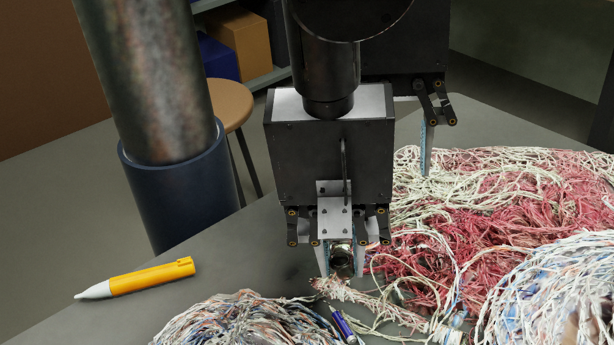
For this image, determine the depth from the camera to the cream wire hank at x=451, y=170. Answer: That's 78.9 cm.
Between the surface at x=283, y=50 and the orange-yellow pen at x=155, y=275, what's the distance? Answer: Straight line: 192.3 cm.
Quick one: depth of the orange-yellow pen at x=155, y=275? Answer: 69.5 cm.
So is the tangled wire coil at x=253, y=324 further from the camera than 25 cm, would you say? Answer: yes
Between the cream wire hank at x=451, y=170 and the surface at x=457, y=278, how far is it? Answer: The distance is about 20.9 cm.
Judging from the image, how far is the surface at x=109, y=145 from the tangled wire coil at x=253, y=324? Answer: Best guess: 193.3 cm.
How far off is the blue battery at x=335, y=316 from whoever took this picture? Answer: I'd estimate 63.4 cm.
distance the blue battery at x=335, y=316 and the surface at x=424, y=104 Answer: Just about 26.2 cm.
